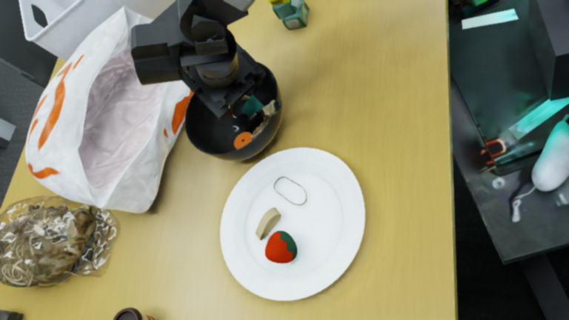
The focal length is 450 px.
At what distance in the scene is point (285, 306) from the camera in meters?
0.61

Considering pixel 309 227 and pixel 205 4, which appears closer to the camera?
pixel 205 4

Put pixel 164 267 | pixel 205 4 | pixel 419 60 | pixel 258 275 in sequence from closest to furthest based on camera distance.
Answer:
pixel 205 4 < pixel 258 275 < pixel 419 60 < pixel 164 267

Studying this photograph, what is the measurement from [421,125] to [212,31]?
0.32 metres

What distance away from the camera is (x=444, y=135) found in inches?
24.18

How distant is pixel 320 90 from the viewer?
73.4 cm

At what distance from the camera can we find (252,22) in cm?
87.0

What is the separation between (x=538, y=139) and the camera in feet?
2.22

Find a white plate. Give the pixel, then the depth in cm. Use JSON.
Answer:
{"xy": [332, 200], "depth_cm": 64.3}

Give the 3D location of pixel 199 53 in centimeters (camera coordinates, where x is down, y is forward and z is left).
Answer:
(-11.8, 50.1, 9.4)

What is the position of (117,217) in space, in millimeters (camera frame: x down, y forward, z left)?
(103, 811, 301)

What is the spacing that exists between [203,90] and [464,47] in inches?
18.33

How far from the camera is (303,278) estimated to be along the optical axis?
0.60m

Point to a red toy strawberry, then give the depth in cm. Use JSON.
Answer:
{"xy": [281, 248], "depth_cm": 59.9}

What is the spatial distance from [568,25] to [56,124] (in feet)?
2.60

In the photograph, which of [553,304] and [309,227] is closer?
[309,227]

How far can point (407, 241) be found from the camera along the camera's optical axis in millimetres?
577

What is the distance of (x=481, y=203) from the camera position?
68.9cm

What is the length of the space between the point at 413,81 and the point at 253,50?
1.030 ft
